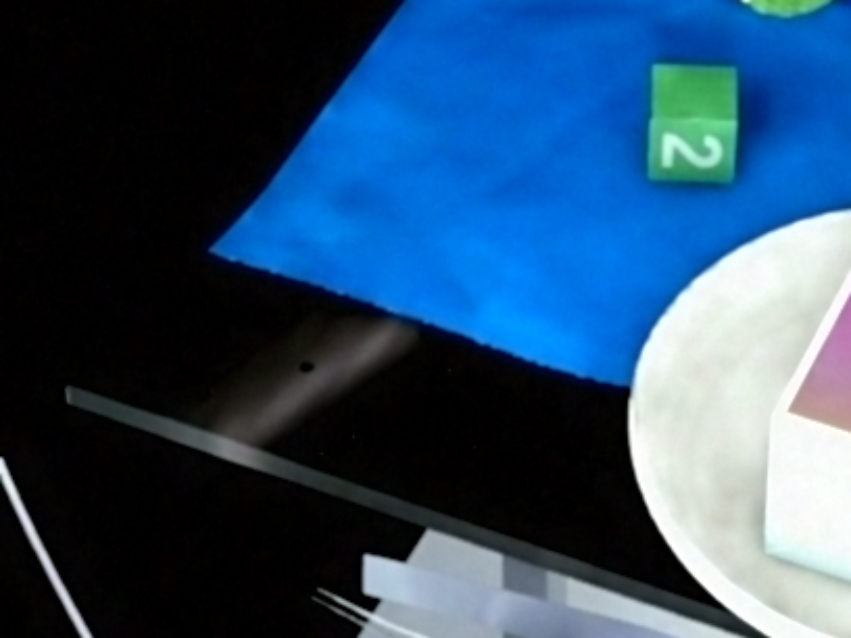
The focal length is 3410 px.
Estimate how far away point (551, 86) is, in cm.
124.3
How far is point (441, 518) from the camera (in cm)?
108.8
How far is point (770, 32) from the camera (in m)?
1.268
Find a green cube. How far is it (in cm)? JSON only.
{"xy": [678, 153], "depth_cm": 119.5}
